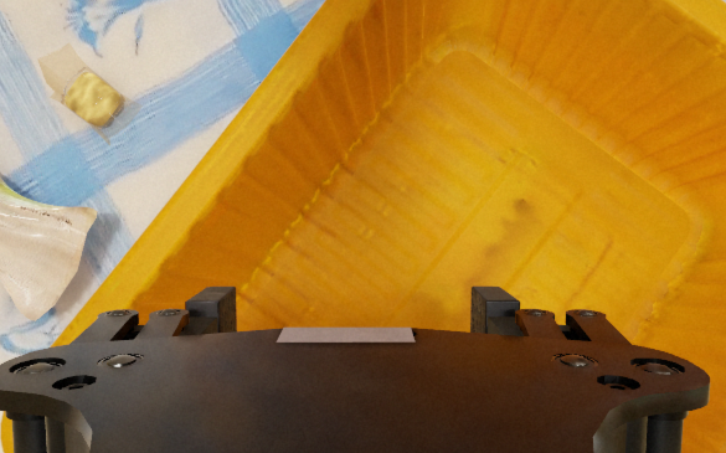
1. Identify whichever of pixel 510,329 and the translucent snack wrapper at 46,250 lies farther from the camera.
The farther one is the translucent snack wrapper at 46,250.
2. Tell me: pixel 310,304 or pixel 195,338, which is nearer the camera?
Pixel 195,338 is nearer the lens.
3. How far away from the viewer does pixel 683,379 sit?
0.07 meters from the camera.
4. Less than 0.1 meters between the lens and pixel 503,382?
yep
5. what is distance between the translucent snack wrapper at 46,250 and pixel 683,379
They're about 0.24 meters apart.
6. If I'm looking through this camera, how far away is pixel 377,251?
Estimated at 0.26 meters.
